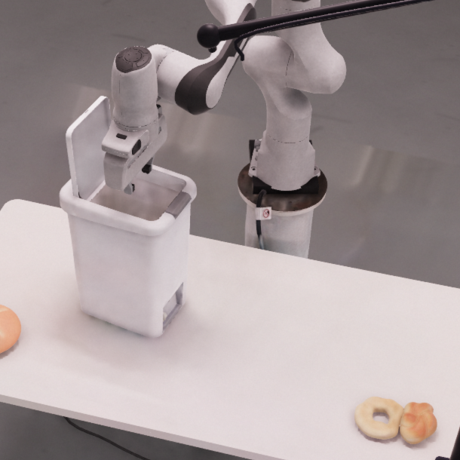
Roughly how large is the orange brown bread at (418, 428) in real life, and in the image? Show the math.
Physical size ≈ 8.9 cm
Edges: (418, 402), (418, 443)
Size in the image = 443 - 402 = 41 px
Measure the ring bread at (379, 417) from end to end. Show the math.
Physical size ≈ 9.5 cm
Edges: (354, 413), (400, 421)
Size in the image = √((400 - 354)² + (421 - 413)²) = 47 px
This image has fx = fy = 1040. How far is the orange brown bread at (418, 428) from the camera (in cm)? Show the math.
Distance = focal length × physical size / size in the image = 1040 × 8.9 / 41 = 225.8 cm
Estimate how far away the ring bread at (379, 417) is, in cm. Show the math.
Distance = focal length × physical size / size in the image = 1040 × 9.5 / 47 = 210.2 cm
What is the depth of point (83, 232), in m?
2.201
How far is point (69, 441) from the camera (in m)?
3.057
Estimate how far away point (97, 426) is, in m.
3.099
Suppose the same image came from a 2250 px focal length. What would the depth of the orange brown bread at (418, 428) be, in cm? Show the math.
Distance = focal length × physical size / size in the image = 2250 × 8.9 / 41 = 488.4 cm
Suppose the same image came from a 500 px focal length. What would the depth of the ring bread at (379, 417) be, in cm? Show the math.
Distance = focal length × physical size / size in the image = 500 × 9.5 / 47 = 101.1 cm
